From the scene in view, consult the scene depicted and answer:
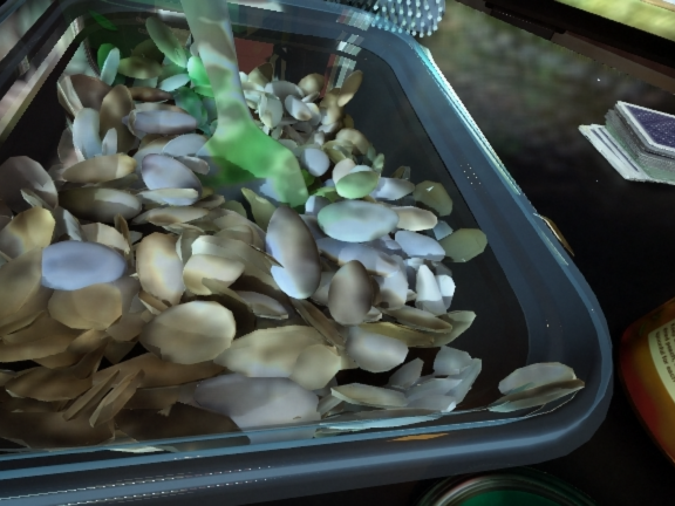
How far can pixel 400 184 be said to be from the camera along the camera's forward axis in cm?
12.6

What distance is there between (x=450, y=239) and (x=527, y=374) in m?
0.04

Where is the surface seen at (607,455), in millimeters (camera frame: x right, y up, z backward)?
(92, -69, -130)

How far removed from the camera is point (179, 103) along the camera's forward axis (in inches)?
6.39

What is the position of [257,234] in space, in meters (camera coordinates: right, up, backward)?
(-0.021, 0.005, -0.097)

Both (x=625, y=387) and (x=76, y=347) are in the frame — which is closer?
(x=76, y=347)

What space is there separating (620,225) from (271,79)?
21.0cm

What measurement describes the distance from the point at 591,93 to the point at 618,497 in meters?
0.35

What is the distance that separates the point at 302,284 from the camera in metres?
0.08

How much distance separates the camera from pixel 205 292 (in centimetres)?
7.6

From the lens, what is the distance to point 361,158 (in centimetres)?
16.5

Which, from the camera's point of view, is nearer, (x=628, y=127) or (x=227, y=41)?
(x=227, y=41)

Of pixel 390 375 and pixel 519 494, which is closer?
pixel 390 375

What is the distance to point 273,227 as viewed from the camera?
3.52 inches

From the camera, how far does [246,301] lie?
0.08 meters

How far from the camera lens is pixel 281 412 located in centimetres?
7.2

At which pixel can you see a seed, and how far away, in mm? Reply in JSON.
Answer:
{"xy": [345, 226], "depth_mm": 100}

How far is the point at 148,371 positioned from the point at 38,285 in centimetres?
2.8
